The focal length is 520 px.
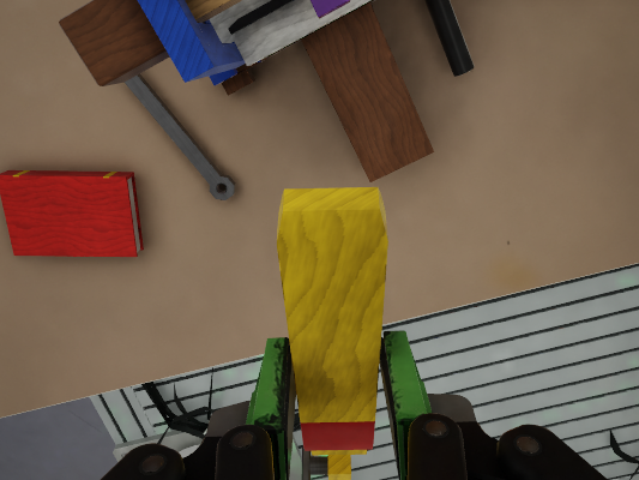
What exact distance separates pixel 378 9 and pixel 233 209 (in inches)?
7.82

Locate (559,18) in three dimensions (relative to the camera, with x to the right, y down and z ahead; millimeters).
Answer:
(183, -168, 387)

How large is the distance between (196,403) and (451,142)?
48.2cm

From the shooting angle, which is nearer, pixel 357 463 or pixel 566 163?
pixel 566 163

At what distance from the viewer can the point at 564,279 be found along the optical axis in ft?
1.524

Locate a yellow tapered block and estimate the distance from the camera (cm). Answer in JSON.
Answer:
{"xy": [345, 358], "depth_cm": 14.0}

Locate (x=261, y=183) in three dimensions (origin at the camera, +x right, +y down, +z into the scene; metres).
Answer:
(-0.048, -0.048, 0.438)

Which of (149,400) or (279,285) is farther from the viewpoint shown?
(149,400)

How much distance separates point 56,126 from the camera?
0.425 meters

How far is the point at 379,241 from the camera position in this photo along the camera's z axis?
0.361 feet

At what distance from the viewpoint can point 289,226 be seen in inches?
4.22

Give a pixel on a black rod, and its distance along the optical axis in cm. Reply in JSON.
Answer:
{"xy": [462, 58], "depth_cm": 36.3}

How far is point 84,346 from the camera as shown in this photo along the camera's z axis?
0.500 m

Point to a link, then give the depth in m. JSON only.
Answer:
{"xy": [213, 174], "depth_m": 0.428}

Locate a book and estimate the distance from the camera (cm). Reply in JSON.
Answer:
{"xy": [108, 220], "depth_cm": 43.4}

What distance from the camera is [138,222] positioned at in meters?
0.451

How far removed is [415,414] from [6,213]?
42.5cm

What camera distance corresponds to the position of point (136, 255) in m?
0.445

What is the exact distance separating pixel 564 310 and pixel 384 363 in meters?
0.567

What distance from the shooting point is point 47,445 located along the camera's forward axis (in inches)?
66.97

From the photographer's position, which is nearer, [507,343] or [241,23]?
[241,23]
